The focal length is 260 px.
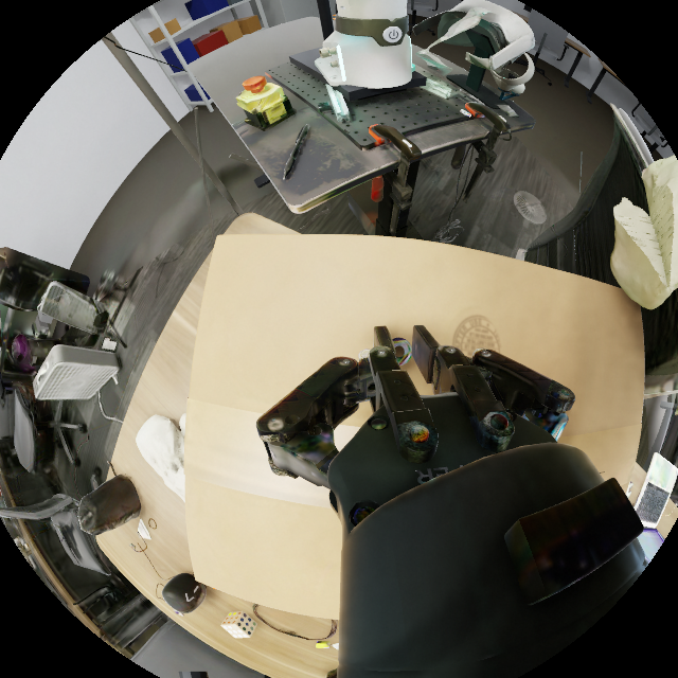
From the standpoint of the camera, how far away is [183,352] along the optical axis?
0.48 metres

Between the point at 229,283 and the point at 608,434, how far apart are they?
37.6 centimetres

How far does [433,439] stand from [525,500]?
41 mm

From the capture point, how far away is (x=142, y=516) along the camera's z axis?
43.7 centimetres

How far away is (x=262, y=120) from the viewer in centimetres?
35.2

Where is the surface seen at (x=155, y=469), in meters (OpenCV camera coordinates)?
(-0.405, 0.288, 0.432)

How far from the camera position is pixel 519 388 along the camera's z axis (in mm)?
97

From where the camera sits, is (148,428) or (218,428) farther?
(148,428)

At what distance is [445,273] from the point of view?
0.606 ft

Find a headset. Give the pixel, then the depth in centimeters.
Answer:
[431,59], 24.4 centimeters

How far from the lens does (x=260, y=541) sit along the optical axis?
167 mm

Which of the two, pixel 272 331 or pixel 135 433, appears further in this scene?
pixel 135 433

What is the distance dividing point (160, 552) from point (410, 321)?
2.658ft

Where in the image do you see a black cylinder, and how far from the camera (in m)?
(121, 506), 0.377 m

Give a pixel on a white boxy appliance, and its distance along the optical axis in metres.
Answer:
(73, 364), 0.924 metres

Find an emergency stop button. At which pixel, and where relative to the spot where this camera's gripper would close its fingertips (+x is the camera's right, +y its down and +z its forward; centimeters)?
[261, 110], offset (-17.8, -40.6, 16.1)

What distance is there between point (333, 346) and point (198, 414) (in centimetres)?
12.2

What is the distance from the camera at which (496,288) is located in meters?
0.18

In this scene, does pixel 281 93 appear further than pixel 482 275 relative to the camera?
Yes

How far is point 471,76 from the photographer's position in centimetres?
32.1

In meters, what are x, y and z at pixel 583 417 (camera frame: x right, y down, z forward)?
(0.213, 0.069, 0.153)
